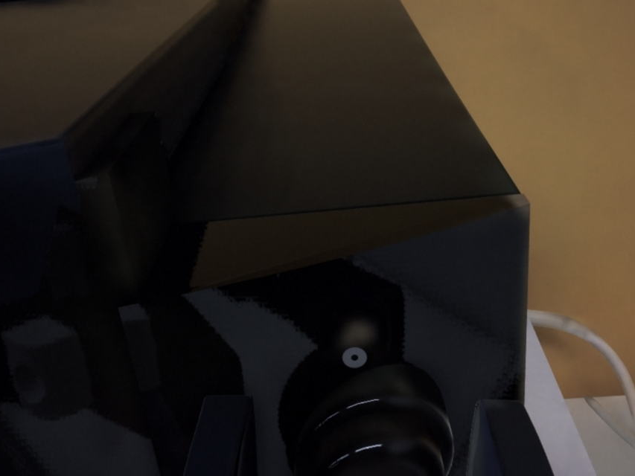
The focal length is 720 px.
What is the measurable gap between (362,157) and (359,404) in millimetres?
56

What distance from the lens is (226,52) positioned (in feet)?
0.784

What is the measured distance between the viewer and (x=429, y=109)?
0.172 meters

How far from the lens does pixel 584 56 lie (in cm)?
58.3

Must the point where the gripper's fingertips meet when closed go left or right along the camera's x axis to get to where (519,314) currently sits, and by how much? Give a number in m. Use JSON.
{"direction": "right", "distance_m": 0.029}

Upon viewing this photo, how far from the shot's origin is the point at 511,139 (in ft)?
2.019

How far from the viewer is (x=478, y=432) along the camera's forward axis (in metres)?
0.112

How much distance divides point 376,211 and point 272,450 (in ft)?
0.144

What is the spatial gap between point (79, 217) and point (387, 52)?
6.00 inches

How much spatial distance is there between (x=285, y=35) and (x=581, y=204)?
45.4 cm

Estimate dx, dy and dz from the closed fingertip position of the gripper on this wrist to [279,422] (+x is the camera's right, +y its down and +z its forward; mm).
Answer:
(-13, -2, 5)

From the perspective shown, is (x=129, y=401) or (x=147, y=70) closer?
(x=129, y=401)

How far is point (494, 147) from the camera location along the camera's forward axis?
619mm

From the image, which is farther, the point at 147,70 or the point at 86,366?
the point at 147,70

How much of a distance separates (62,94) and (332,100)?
3.40 inches

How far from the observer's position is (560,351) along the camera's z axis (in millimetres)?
711

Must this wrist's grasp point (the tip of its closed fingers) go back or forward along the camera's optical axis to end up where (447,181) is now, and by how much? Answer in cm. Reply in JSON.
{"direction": "forward", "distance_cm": 1.9}

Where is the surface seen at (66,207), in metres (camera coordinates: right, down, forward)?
(-0.033, -0.004, 0.095)

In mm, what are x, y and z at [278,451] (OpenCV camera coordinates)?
(-7, 36, 120)

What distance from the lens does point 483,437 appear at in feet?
0.345

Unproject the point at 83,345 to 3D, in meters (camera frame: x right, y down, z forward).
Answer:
(-0.034, 0.015, 0.103)

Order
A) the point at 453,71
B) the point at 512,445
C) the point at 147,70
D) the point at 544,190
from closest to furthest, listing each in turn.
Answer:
1. the point at 512,445
2. the point at 147,70
3. the point at 453,71
4. the point at 544,190

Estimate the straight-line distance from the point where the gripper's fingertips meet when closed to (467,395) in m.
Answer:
0.027

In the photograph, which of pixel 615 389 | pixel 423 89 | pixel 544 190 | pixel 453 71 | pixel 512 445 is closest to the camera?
pixel 512 445

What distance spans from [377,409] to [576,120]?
1.810 feet

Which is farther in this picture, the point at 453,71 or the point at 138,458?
the point at 453,71

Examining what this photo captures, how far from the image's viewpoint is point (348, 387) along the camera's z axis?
0.117m
